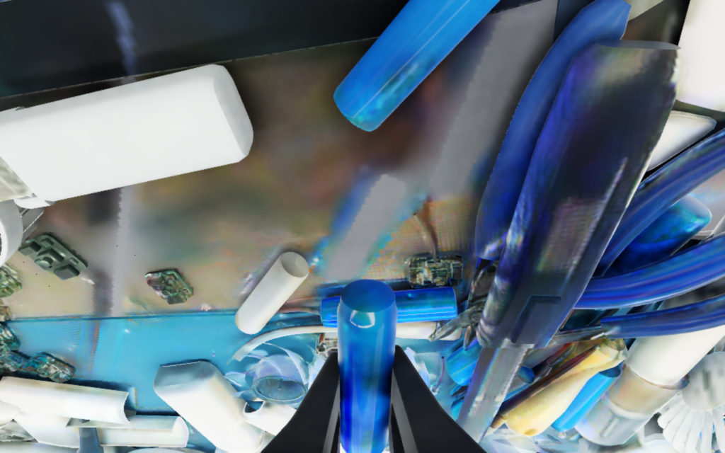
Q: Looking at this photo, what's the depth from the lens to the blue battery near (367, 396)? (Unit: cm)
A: ~9.6 cm
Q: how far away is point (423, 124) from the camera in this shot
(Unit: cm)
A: ~11.4 cm
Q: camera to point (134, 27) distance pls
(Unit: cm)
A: ~10.0 cm
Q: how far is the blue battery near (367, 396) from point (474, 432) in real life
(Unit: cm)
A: ~12.1 cm
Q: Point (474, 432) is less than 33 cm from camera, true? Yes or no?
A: yes
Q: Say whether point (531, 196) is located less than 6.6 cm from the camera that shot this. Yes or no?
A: no
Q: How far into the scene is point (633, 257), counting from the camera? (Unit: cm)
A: ~13.4 cm
